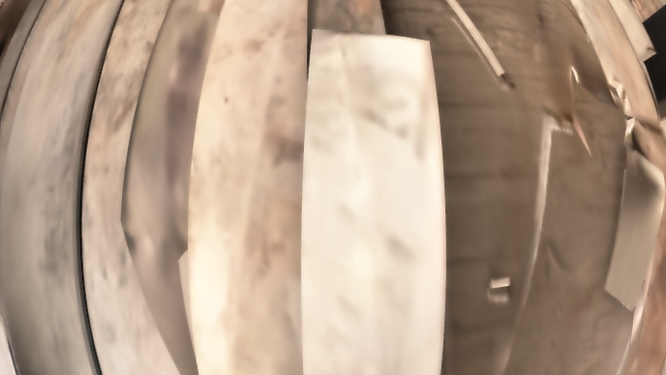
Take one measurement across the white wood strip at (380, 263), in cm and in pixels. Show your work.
Real size ≈ 5.1 cm
Edges: (301, 263), (446, 263)
Size in the image = 446 - 301 = 145 px
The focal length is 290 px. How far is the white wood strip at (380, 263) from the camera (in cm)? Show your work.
Distance = focal length · real size / size in the image = 290 · 5.1 / 145 = 10.2 cm
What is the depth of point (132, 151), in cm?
12.6
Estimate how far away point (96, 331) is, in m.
0.122
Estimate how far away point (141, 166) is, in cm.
12.5
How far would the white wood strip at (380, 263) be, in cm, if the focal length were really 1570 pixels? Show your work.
Distance = focal length · real size / size in the image = 1570 · 5.1 / 145 = 55.2 cm
